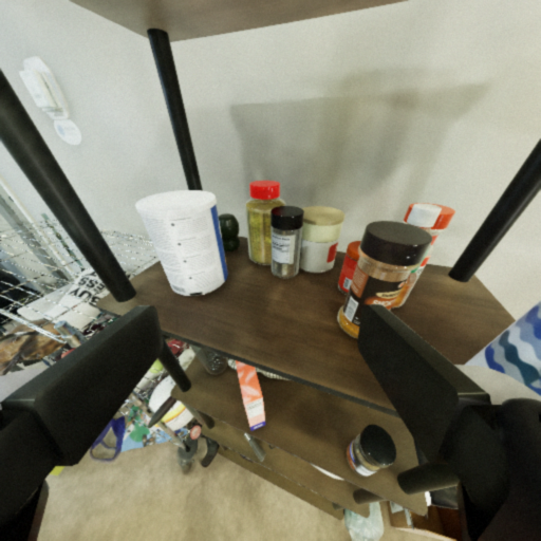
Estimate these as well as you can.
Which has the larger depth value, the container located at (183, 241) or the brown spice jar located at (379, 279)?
The container.
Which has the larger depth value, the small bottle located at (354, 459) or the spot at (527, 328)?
The small bottle located at (354, 459).
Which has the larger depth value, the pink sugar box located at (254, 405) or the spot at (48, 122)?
The spot at (48, 122).
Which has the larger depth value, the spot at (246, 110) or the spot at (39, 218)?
The spot at (39, 218).
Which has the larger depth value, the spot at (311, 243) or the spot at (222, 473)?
The spot at (222, 473).
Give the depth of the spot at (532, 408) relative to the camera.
1.2 inches.
